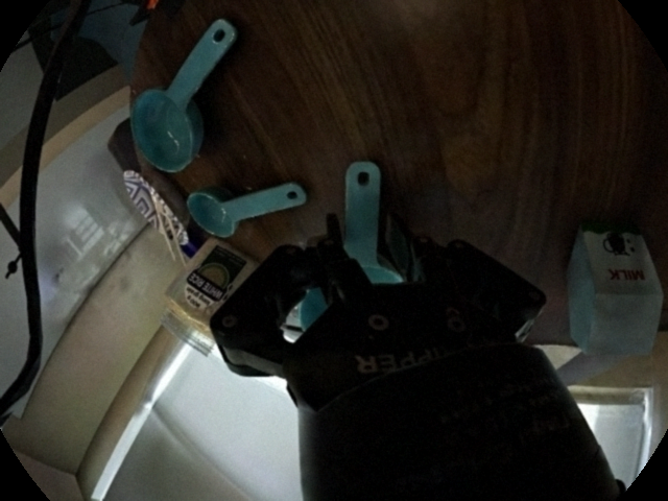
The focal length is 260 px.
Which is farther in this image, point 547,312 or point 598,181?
point 547,312

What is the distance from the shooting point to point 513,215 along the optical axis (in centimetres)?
13.8

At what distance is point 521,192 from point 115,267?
197.3cm

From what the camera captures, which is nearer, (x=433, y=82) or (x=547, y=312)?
(x=433, y=82)

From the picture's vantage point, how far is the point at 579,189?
0.100m

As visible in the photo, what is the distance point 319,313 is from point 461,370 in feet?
0.694

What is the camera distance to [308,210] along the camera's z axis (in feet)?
0.745

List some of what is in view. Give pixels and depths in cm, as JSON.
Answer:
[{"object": "blue measuring cup", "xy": [179, 139], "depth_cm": 21.0}, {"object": "milk box", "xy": [601, 294], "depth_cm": 8.0}]

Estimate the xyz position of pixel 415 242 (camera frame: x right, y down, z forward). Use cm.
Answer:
(4.1, -0.4, 12.5)

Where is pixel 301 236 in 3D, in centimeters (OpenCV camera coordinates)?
(-3.3, -1.4, 26.3)

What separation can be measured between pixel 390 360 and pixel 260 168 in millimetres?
193

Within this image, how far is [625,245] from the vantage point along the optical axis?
0.274 feet

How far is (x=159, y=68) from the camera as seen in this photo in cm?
16.0

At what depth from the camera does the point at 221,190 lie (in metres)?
0.237

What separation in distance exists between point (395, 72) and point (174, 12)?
17.4 cm

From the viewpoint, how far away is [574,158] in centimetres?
9.1

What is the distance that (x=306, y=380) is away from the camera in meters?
0.064

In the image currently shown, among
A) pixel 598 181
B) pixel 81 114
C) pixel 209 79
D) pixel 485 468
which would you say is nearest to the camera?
pixel 485 468
